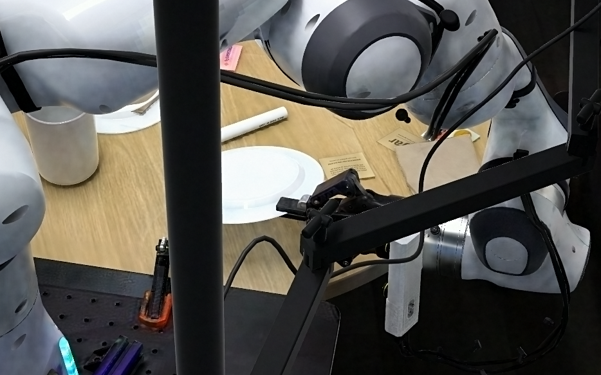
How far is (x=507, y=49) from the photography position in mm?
1100

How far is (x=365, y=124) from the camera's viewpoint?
167.8cm

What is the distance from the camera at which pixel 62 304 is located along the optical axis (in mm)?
1235

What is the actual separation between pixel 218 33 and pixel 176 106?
37 mm

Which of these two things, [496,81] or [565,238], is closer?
[496,81]

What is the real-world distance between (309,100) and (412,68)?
113 millimetres

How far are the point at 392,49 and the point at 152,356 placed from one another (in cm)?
44.1

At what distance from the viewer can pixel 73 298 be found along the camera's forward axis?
4.073ft

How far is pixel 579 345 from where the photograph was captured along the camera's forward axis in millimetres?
2325

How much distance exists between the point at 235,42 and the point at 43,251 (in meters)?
0.665

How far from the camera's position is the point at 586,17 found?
1029 millimetres

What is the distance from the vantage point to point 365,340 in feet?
7.615

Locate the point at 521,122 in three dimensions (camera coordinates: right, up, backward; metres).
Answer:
(0.234, 0.069, -1.285)

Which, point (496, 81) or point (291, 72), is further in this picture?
point (496, 81)

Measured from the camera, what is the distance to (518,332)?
7.690ft

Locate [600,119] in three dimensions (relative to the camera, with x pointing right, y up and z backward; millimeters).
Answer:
(505, 114, -2045)

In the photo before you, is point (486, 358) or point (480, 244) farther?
point (486, 358)

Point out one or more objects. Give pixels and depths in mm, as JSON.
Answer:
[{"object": "white pen", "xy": [257, 123], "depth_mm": 1654}, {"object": "brown sugar packet", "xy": [408, 137], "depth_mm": 1660}]
